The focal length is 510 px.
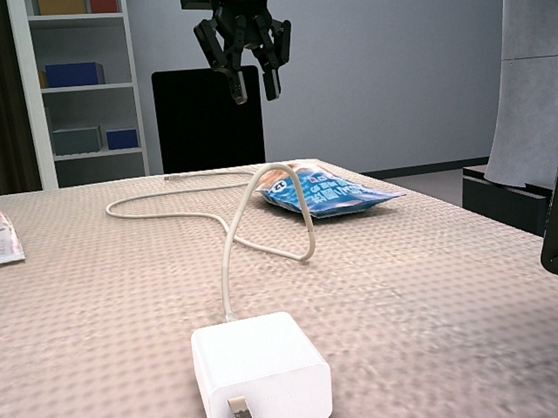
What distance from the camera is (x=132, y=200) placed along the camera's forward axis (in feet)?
2.19

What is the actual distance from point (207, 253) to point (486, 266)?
8.66 inches

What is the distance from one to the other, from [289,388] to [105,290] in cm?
21.3

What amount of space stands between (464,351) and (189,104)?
172.9 cm

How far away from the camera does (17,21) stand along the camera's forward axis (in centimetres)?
111.8

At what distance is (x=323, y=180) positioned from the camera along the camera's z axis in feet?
1.75

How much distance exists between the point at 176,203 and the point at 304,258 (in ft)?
0.95

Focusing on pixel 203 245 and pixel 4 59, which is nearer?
pixel 203 245

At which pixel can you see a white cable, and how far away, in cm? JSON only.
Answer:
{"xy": [225, 291], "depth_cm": 28.7}

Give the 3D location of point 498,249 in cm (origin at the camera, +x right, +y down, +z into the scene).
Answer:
(16.8, 3.1, 38.9)

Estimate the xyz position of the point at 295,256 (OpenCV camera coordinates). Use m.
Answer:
(0.013, 0.037, 0.398)

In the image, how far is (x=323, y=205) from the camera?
489 millimetres

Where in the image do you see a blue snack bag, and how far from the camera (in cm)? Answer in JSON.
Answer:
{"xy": [339, 195], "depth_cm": 50.7}

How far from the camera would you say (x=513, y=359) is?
0.24 m

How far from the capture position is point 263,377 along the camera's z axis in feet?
0.64

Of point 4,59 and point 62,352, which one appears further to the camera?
point 4,59

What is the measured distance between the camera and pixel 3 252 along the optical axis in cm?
45.3

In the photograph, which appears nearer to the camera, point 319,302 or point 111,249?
point 319,302

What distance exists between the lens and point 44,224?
57.8 cm
